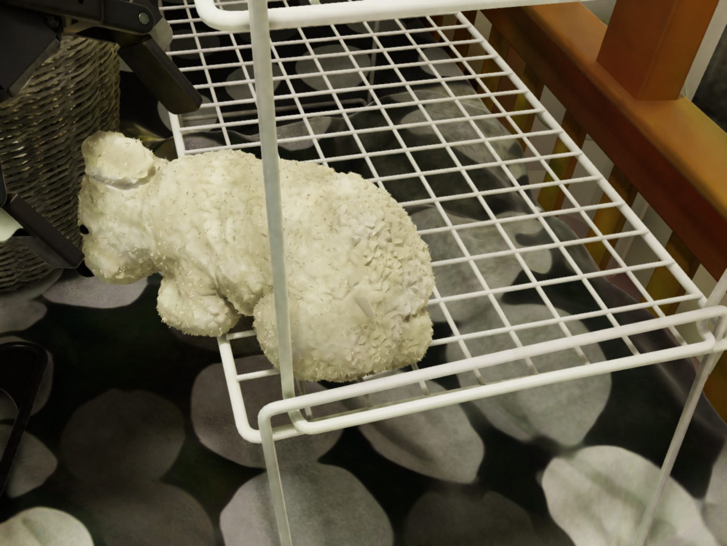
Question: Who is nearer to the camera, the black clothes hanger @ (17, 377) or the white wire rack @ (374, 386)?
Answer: the white wire rack

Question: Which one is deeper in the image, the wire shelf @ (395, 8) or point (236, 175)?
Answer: point (236, 175)

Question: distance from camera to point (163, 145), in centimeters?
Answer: about 72.9 cm

